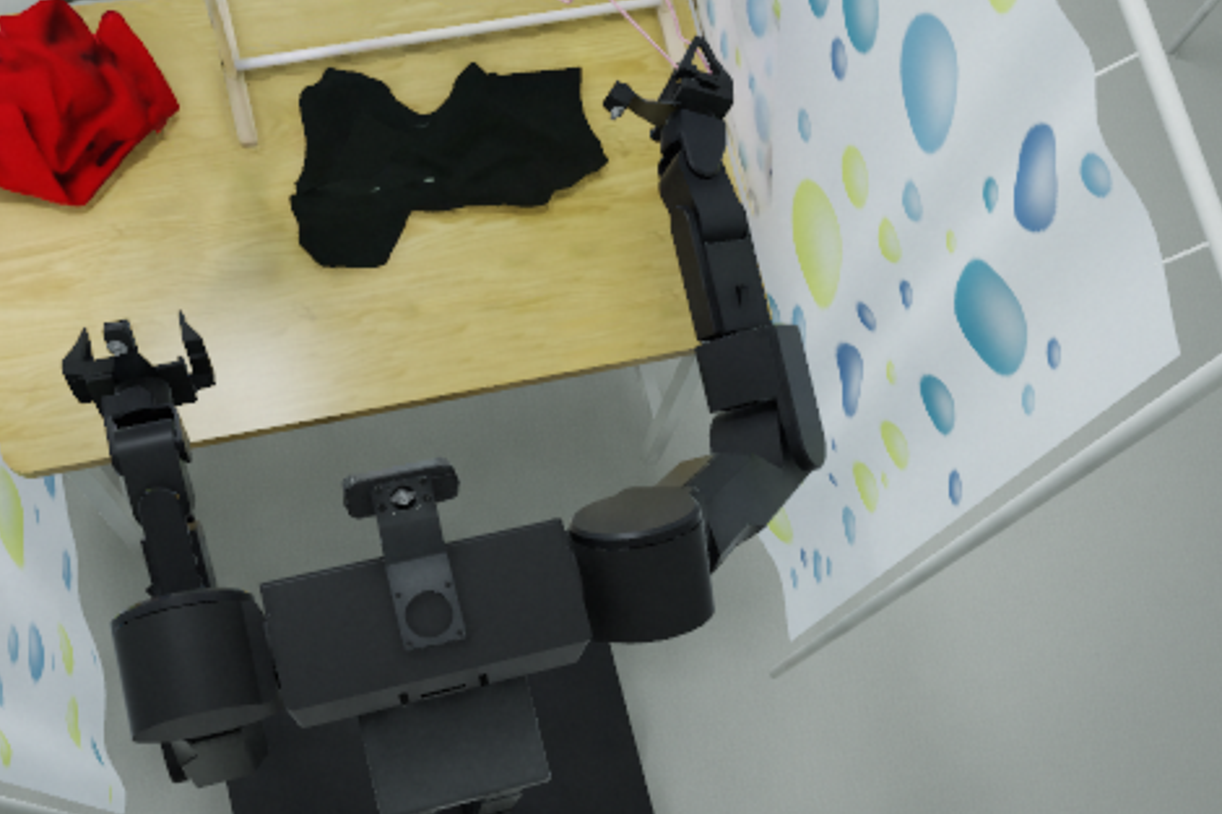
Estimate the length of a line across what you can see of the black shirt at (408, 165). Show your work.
Actual span ≈ 39.1 cm
Endpoints: (301, 169), (608, 158)
Apparent span = √((608 − 301)² + (169 − 158)²) = 307 px
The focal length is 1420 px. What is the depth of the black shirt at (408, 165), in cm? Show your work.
Depth = focal length × actual span ÷ apparent span = 1420 × 39.1 ÷ 307 = 180.9 cm
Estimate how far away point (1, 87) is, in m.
1.652
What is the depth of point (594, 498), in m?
2.533
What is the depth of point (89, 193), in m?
1.730
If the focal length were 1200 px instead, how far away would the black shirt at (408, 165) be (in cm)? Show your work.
Depth = focal length × actual span ÷ apparent span = 1200 × 39.1 ÷ 307 = 152.8 cm
